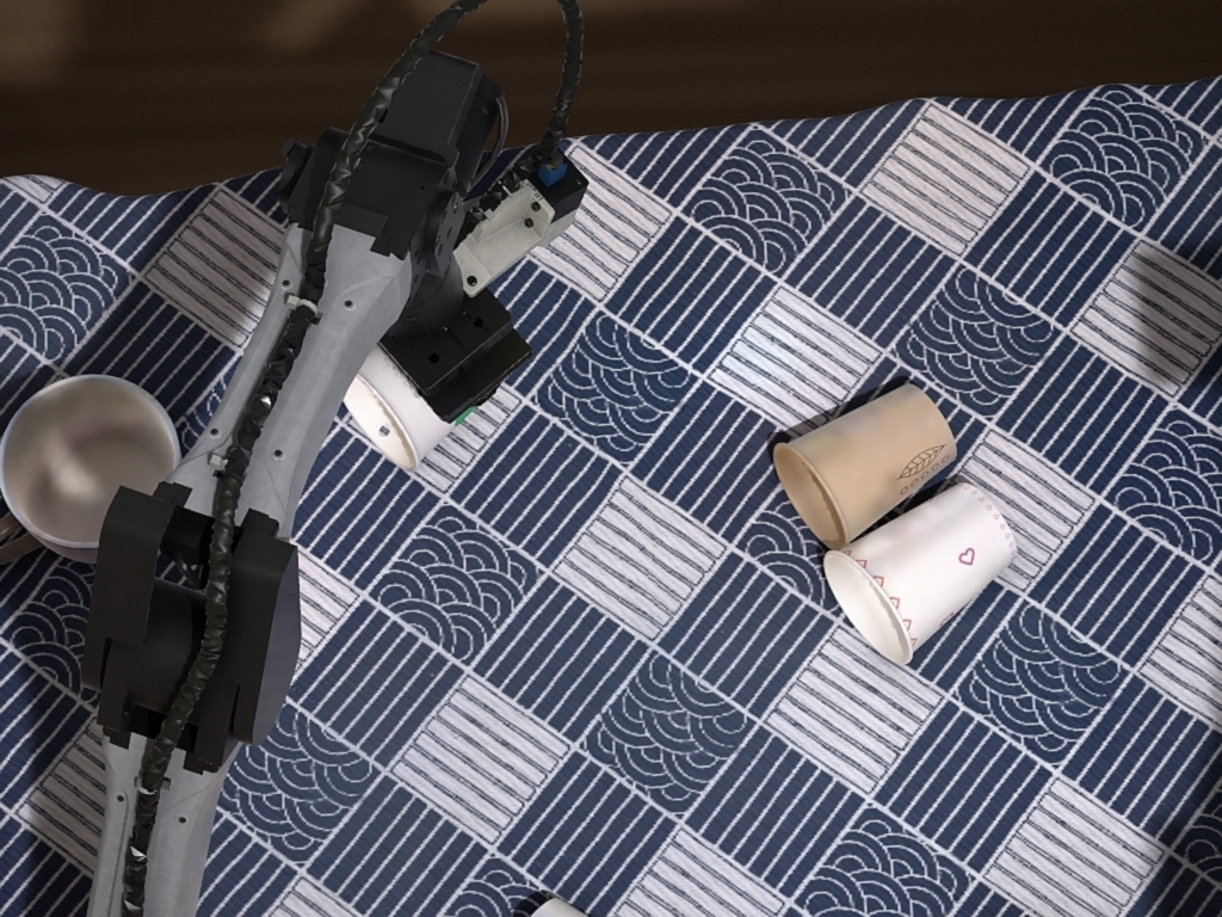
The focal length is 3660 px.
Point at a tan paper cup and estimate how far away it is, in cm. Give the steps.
Position in the image: (839, 492)
Endpoints: (792, 505), (948, 426)
Apparent size = √((948 - 792)² + (505 - 426)²) = 175 px
Physical size ≈ 10.5 cm
Distance = focal length × physical size / apparent size = 3660 × 10.5 / 175 = 219.6 cm
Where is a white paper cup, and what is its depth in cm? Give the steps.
Position in the image: (933, 546)
Endpoints: (852, 622), (984, 494)
Apparent size = √((984 - 852)² + (622 - 494)²) = 184 px
Physical size ≈ 11.0 cm
Distance = focal length × physical size / apparent size = 3660 × 11.0 / 184 = 218.8 cm
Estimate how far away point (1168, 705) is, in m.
2.107
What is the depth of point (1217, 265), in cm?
218.8
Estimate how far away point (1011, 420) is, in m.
2.161
